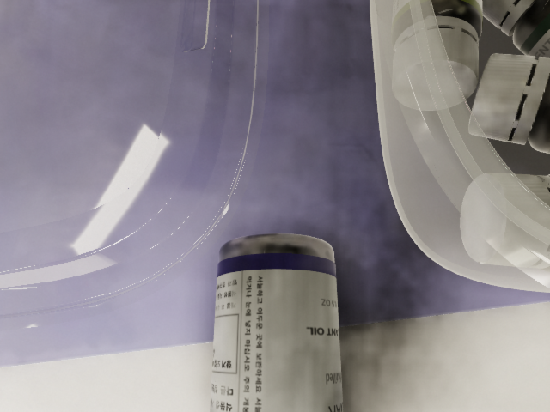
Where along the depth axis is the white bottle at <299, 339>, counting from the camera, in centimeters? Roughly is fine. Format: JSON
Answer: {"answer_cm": 6}
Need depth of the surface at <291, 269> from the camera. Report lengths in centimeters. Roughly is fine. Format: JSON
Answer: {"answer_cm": 7}
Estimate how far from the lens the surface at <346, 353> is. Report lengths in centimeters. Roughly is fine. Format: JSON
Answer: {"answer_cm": 10}
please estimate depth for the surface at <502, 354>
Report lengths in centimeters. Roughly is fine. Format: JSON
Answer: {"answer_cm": 10}
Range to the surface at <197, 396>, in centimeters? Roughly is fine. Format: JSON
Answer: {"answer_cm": 9}
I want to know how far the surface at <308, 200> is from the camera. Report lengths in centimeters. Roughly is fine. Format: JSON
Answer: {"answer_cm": 11}
